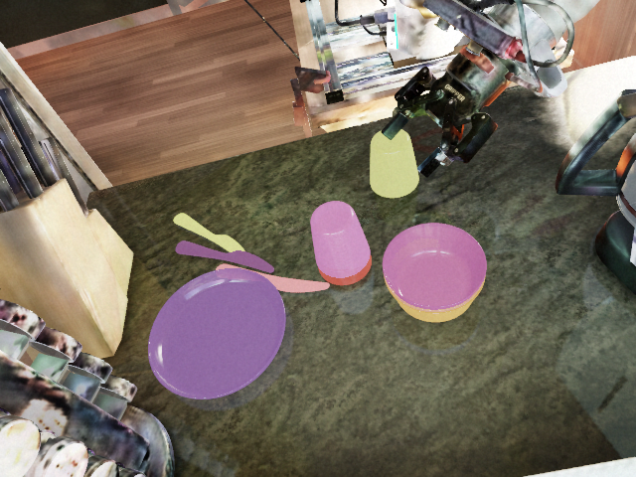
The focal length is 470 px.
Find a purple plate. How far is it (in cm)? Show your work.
Position in the image: (217, 354)
Opposite edges: (164, 386), (270, 281)
Apparent size = sqrt((270 - 164)**2 + (386 - 281)**2) = 149 px
Actual size ~ 18.8 cm
Depth = focal length * actual size / apparent size = 470 * 18.8 / 149 = 59.3 cm
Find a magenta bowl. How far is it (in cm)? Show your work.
Position in the image: (455, 264)
Opposite edges: (401, 232), (467, 298)
Apparent size = sqrt((467 - 401)**2 + (298 - 232)**2) = 93 px
Actual size ~ 11.4 cm
Depth = focal length * actual size / apparent size = 470 * 11.4 / 93 = 57.6 cm
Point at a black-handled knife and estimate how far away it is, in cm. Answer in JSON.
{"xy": [8, 146], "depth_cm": 52.4}
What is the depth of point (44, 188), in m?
0.58
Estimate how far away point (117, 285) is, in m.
0.67
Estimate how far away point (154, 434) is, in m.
0.54
